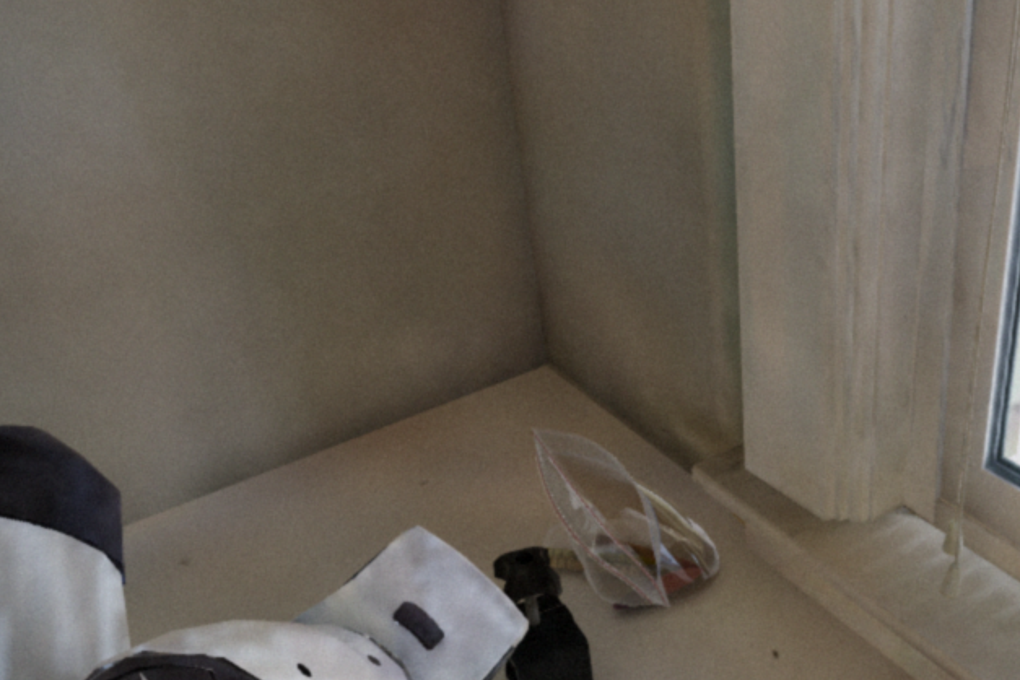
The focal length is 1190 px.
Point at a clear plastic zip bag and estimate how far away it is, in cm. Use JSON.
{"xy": [576, 498], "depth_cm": 79.0}
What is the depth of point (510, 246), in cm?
107.6
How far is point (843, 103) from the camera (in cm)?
63.8
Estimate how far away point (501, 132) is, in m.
1.026
